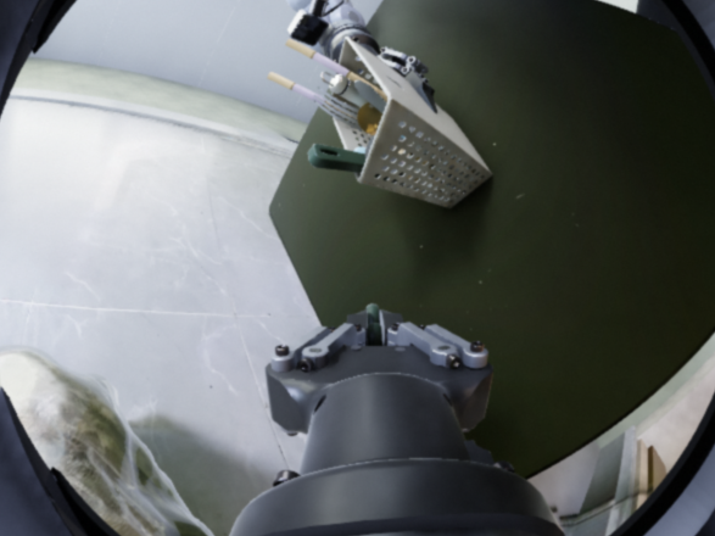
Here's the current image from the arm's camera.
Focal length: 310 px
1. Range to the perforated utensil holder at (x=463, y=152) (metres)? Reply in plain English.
The perforated utensil holder at (x=463, y=152) sits about 0.249 m away.
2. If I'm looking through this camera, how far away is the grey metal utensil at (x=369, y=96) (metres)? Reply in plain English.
Around 0.238 m.
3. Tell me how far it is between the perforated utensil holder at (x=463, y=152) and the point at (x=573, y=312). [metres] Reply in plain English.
My estimate is 0.169 m.
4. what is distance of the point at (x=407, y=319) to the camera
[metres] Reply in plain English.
Approximately 0.369 m.
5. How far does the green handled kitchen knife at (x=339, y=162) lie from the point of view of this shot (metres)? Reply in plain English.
Around 0.222 m.
